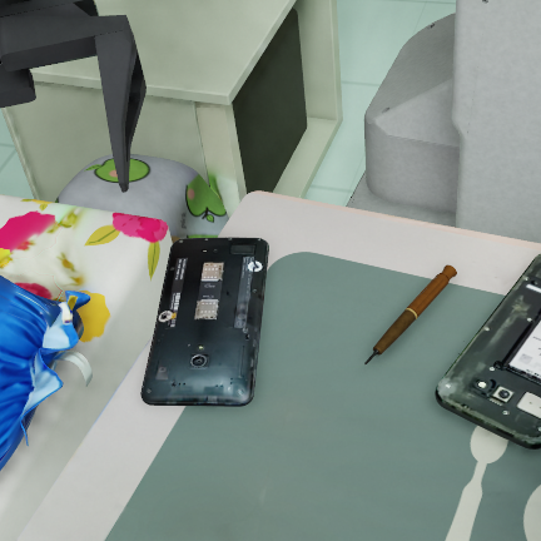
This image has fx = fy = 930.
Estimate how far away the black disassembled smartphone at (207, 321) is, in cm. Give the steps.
Physical size ~ 7.2 cm
Edges: (156, 316), (261, 327)
Size in pixels = sqrt((261 - 156)**2 + (327 - 316)**2) = 106 px
Depth = focal length * physical size / size in pixels = 930 * 7.2 / 106 = 63.2 cm
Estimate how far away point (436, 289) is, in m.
0.603
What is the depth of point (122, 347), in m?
0.897
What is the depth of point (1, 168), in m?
1.710
